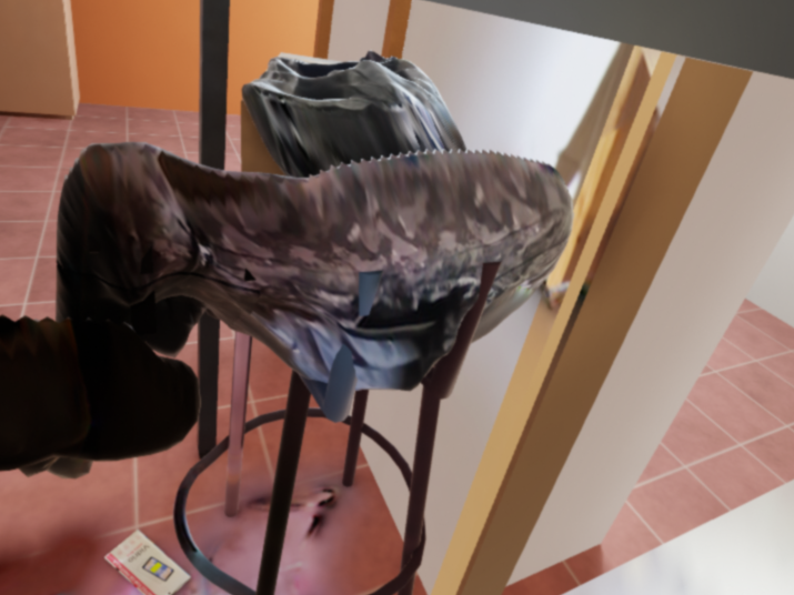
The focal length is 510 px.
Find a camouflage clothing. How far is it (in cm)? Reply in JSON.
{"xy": [215, 232], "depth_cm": 41.5}
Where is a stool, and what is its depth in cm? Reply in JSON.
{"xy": [295, 415], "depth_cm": 70.1}
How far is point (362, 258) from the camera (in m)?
0.46
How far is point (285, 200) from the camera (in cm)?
41.0
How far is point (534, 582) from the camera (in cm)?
121.4
